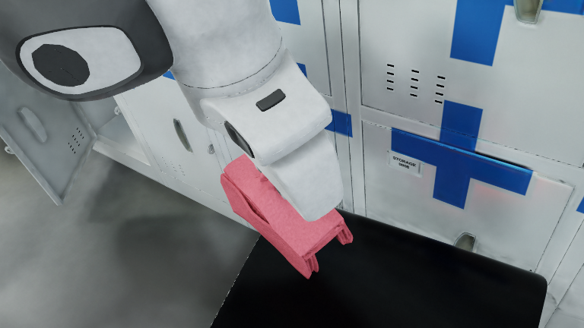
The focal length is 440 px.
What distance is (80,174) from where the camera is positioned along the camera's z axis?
59.51 inches

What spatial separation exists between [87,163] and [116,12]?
144.0 cm

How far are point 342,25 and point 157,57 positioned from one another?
1.210 ft

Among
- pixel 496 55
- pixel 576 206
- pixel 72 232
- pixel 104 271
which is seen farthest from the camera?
pixel 72 232

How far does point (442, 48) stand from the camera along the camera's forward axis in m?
0.53

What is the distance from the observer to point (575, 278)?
2.147ft

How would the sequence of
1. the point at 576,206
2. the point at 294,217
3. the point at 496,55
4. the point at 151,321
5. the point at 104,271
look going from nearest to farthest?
the point at 294,217, the point at 496,55, the point at 576,206, the point at 151,321, the point at 104,271

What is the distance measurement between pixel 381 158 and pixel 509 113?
9.00 inches

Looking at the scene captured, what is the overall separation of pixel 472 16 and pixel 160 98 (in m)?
0.75

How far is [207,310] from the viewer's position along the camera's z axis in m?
1.09

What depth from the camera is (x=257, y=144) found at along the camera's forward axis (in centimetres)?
29.6

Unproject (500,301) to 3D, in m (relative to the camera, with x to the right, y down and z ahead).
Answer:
(0.267, 0.176, 0.563)

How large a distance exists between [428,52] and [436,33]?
0.03 metres

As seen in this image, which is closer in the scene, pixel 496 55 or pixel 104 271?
pixel 496 55

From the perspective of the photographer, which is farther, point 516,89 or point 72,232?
point 72,232

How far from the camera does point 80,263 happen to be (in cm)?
124.6

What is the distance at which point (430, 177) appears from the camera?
2.252 ft

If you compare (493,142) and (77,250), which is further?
(77,250)

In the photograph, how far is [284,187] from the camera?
1.064 ft

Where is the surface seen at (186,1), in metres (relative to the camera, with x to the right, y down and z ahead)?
(-0.061, -0.094, 0.257)

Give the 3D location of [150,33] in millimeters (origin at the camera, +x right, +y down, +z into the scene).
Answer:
(-85, -78, 264)

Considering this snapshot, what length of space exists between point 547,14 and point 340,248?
39.8cm

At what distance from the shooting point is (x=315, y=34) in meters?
0.63
